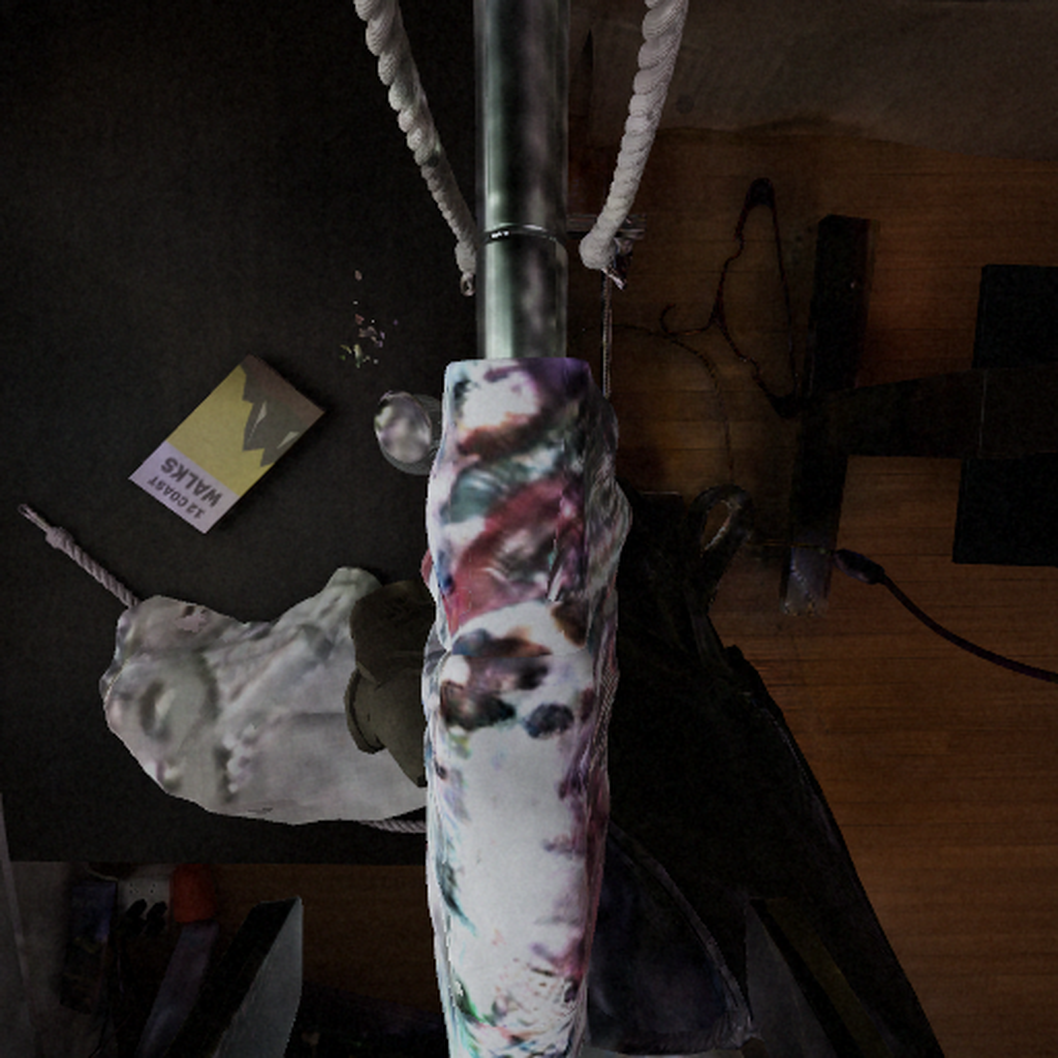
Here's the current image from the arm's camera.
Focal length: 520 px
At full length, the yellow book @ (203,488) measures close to 17.7 cm.
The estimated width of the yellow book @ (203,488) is 9.1 cm.
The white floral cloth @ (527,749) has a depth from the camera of 12.5 cm.
